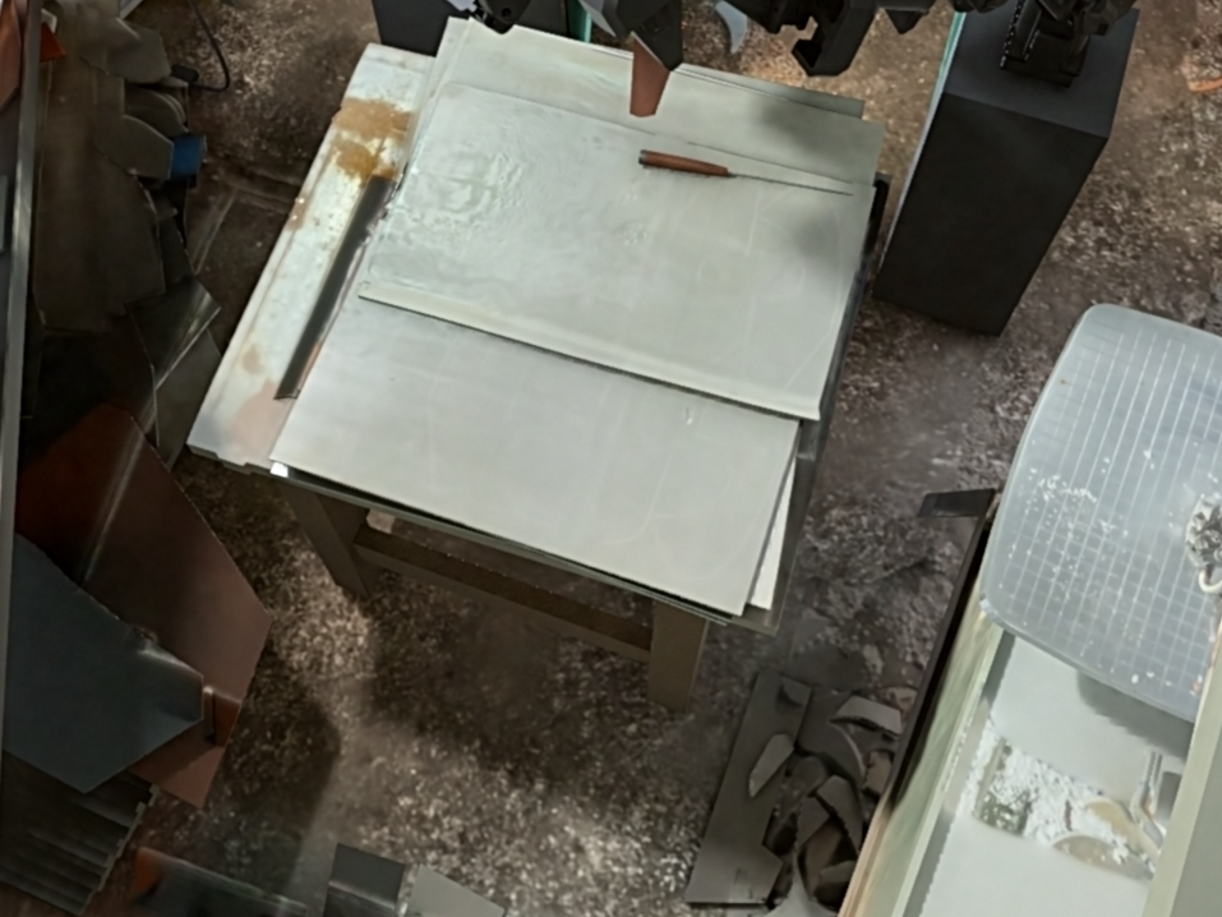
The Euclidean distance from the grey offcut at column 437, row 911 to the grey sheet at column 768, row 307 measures 67.4 cm.
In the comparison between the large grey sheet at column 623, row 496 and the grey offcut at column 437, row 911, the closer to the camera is the large grey sheet.
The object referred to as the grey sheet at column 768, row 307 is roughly 35.1 cm long.
